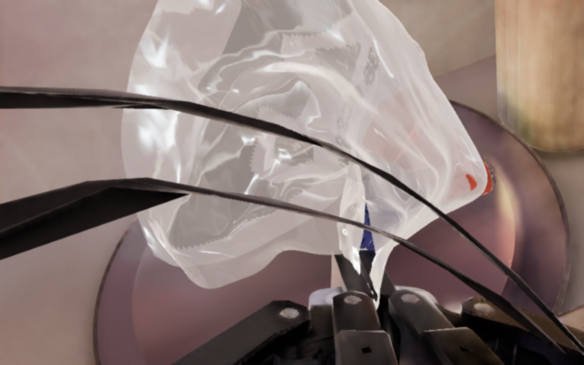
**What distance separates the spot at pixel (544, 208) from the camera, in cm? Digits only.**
24.7

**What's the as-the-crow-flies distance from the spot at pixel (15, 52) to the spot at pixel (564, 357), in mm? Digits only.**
410

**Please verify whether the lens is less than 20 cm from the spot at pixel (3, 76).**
no

